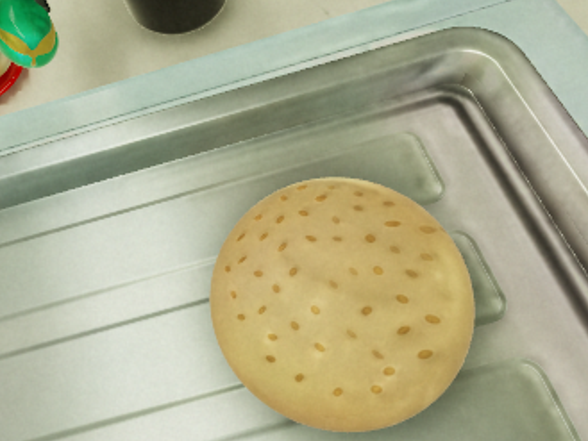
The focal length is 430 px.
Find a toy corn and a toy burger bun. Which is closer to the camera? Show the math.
Toy corn: at (33, 34), depth ≈ 28.9 cm
Toy burger bun: at (351, 274), depth ≈ 9.6 cm
Compare the depths: 9.6 < 28.9
Closer: toy burger bun
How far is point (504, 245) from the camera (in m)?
0.118
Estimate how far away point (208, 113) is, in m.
0.137
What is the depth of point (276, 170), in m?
0.136
